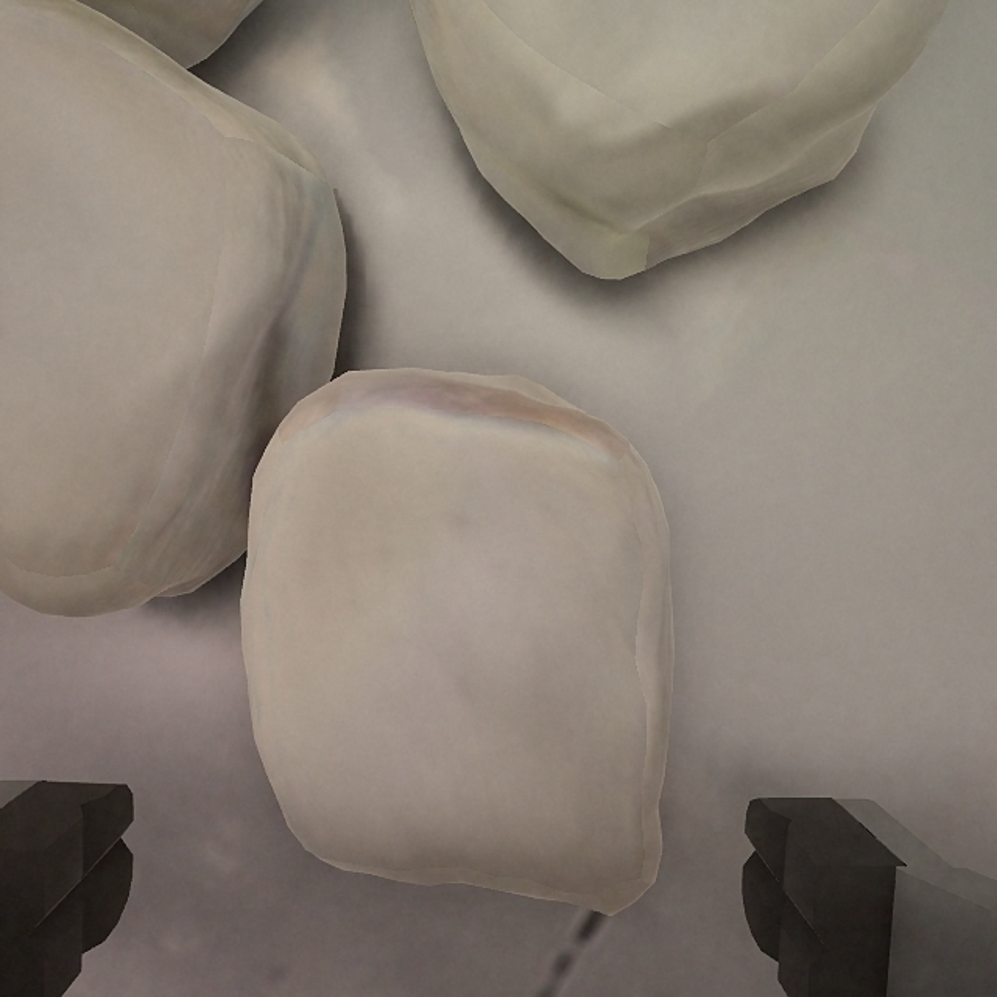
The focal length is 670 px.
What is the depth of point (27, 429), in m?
0.098
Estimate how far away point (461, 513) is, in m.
0.101
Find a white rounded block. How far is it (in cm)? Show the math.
Pixel: (530, 570)
Edges: (440, 884), (474, 373)
Size in the image = √((474 − 440)² + (884 − 373)²) = 512 px
Physical size ≈ 7.7 cm
Depth = focal length × physical size / size in the image = 670 × 7.7 / 512 = 10.1 cm
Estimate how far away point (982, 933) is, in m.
0.062
